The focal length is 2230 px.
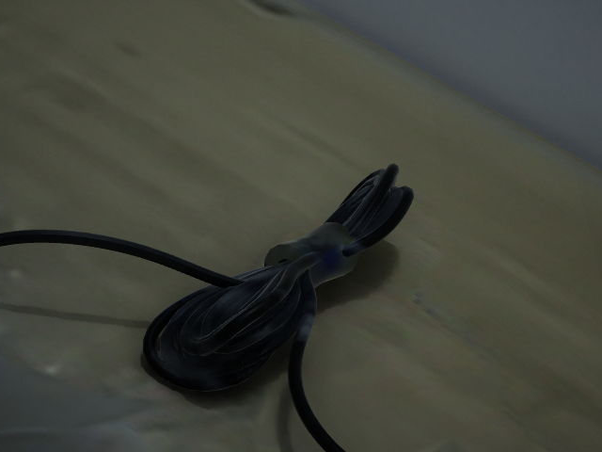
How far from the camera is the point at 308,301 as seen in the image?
0.455m

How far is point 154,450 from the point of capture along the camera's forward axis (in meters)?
0.425

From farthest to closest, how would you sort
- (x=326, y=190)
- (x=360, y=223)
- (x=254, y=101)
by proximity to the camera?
(x=254, y=101) → (x=326, y=190) → (x=360, y=223)

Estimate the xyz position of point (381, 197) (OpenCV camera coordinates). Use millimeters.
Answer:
(18, -6, 493)

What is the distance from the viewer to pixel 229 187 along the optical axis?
52.9 centimetres

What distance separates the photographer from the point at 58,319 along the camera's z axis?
461mm

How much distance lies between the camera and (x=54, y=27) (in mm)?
593

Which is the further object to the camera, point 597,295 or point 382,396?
point 597,295

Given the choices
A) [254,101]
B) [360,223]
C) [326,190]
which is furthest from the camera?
[254,101]

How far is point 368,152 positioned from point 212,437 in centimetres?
14.5

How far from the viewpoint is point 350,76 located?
0.598 m

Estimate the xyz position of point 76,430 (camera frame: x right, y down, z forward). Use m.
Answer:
(-0.043, 0.039, 0.426)

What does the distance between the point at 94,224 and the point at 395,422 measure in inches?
3.63

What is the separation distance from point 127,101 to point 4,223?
78mm

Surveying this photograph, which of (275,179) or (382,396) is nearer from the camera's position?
(382,396)

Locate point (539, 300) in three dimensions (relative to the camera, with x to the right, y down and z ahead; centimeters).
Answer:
(5.4, 1.7, 50.7)

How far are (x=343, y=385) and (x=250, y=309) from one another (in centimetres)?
3.5

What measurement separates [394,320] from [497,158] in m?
0.095

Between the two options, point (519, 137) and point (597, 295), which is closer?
point (597, 295)

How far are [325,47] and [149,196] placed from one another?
0.111 metres

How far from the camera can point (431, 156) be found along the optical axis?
564 millimetres

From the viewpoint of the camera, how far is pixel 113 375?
1.463ft

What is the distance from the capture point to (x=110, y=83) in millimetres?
569
